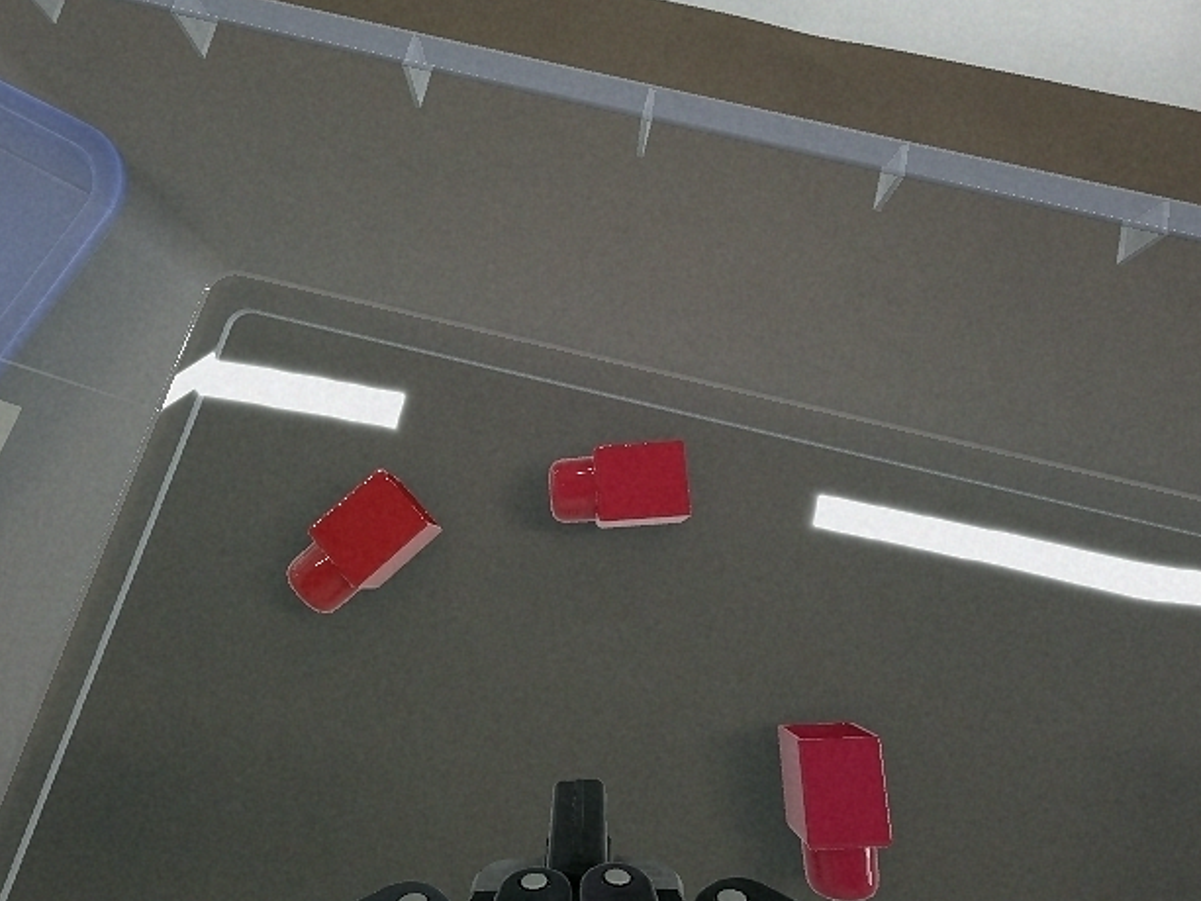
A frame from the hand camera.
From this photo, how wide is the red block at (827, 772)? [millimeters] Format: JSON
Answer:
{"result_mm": 40}
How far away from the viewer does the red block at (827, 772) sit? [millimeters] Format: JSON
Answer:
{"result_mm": 271}
